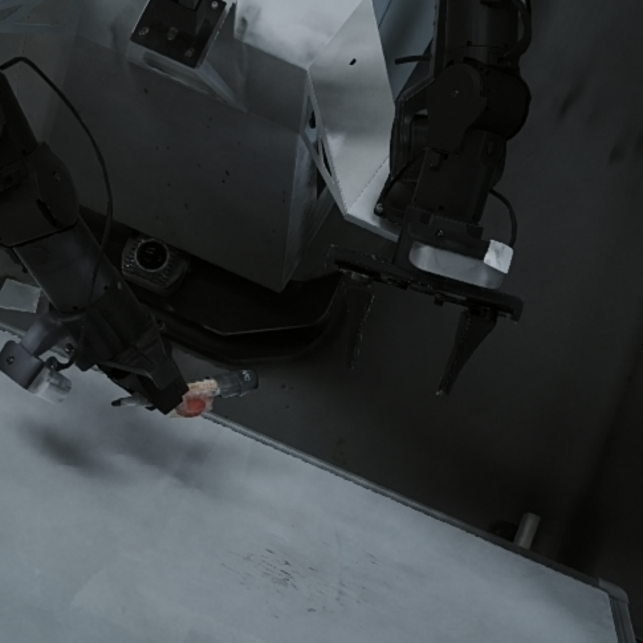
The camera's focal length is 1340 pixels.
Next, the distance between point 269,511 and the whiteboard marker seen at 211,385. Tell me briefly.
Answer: Just about 0.13 m.
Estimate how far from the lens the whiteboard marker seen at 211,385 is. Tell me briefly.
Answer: It's about 1.17 m away.
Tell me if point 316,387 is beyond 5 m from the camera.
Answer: No.
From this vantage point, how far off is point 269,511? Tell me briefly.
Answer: It's roughly 1.20 m from the lens.
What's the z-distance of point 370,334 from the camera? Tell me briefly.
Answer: It's about 2.06 m away.
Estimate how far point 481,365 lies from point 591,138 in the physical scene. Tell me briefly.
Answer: Estimated: 0.42 m.
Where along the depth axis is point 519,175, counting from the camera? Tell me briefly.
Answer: The camera is 2.15 m from point 519,175.
